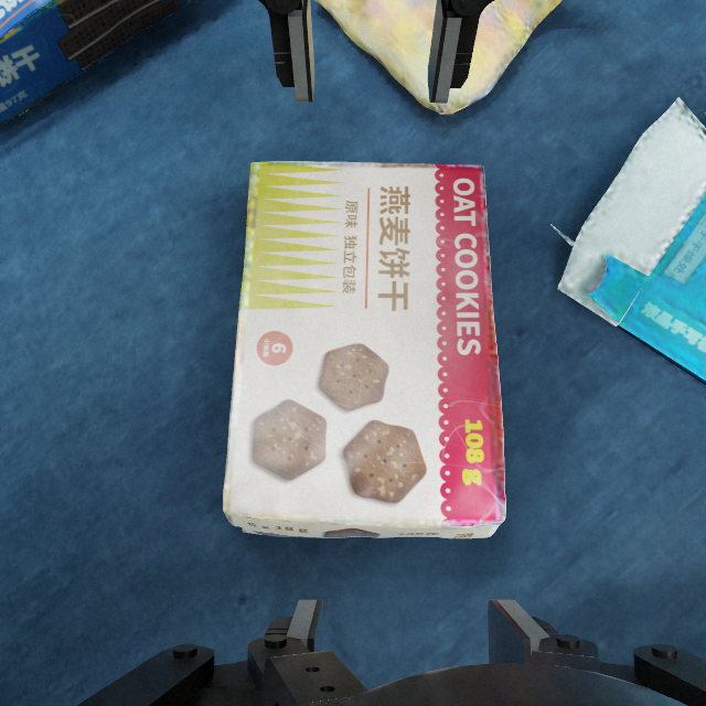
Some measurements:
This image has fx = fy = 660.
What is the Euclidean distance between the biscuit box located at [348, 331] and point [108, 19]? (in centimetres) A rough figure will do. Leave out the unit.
22
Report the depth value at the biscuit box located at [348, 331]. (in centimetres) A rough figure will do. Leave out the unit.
25
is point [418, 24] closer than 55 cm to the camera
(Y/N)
Y
